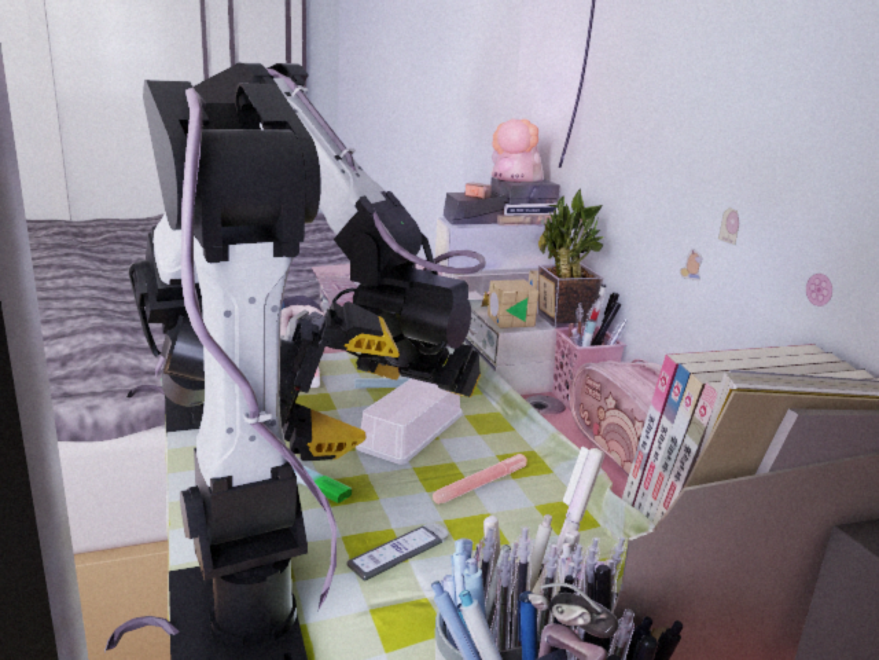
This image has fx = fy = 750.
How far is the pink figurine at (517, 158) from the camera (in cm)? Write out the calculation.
Actual size ≈ 9.4 cm
Edge pixels: (517, 119), (517, 182)
Size in pixels = 182 − 119 = 63 px
Depth = focal length × actual size ÷ size in pixels = 750 × 9.4 ÷ 63 = 111.9 cm
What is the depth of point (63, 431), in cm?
120.1
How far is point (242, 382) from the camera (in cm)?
50.9
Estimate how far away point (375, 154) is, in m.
2.203
